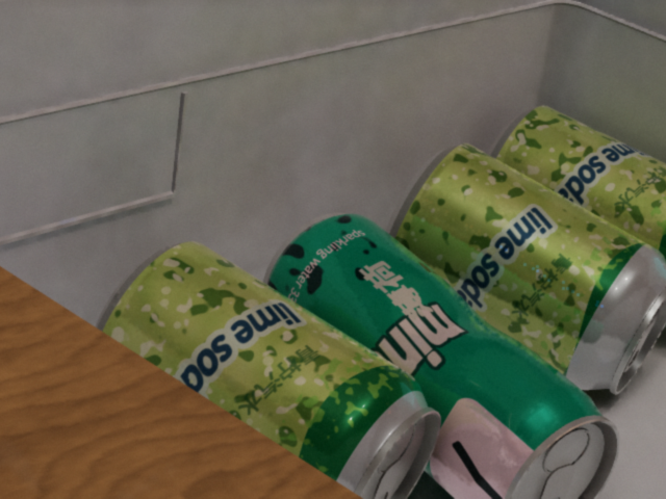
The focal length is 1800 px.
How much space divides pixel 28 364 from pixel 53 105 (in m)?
0.300

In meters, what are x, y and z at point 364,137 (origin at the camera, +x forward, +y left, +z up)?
(0.768, -0.014, 0.048)

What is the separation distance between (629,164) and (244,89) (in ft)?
0.618

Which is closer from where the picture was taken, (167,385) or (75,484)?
(75,484)

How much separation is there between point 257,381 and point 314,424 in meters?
0.025

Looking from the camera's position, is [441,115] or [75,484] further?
[441,115]

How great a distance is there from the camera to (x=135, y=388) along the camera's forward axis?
33.6cm

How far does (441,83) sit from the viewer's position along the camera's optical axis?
795mm

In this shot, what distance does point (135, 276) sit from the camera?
618 millimetres

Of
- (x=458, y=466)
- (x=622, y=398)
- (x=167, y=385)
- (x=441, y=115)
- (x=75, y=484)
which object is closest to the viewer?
(x=75, y=484)

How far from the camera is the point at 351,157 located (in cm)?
76.6

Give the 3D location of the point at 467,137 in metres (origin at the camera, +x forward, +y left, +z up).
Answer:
(0.828, -0.062, 0.051)

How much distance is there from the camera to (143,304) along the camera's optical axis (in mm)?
613

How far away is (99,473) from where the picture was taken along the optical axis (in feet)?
1.013

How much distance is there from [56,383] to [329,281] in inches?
13.54

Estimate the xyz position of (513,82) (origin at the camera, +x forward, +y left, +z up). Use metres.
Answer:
(0.839, -0.084, 0.078)

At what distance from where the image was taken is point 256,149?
0.717 m

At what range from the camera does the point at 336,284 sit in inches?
26.43

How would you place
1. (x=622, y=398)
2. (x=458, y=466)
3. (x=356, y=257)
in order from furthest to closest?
(x=622, y=398) → (x=356, y=257) → (x=458, y=466)

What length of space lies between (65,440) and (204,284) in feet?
0.987

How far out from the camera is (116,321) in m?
0.614

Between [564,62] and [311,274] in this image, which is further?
[564,62]

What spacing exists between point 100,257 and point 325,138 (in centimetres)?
12.2
